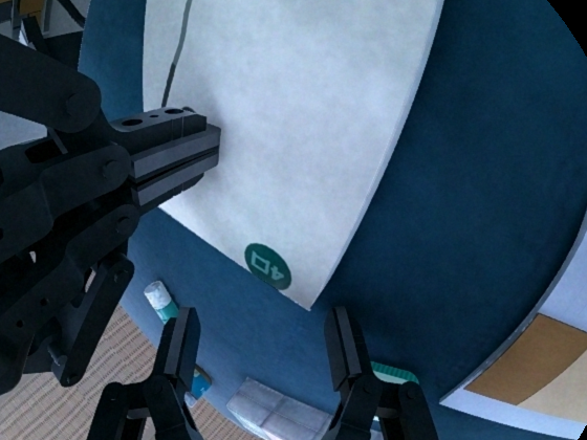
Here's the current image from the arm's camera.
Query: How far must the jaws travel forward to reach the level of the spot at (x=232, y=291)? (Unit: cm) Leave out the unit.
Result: 4.9
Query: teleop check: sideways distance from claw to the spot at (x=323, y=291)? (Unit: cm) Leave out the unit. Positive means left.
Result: -3.2
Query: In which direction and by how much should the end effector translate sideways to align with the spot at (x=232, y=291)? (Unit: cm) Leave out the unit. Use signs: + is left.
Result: 2.2
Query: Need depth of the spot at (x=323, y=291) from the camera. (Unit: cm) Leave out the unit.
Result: 12.9
